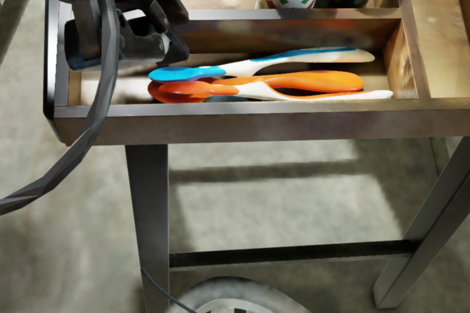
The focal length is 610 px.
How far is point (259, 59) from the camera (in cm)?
42.8
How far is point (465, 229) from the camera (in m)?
1.10
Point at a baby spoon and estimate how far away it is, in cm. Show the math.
Position in the image: (342, 56)
Edge pixels: (149, 78), (366, 51)
Size in the image = √((366 - 149)² + (78 - 51)²) = 219 px
Actual size ≈ 15.7 cm
Depth = focal length · actual size / size in the image = 610 · 15.7 / 219 = 43.7 cm
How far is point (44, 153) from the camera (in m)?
1.14
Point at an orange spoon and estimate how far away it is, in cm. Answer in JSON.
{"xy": [258, 87], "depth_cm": 40.9}
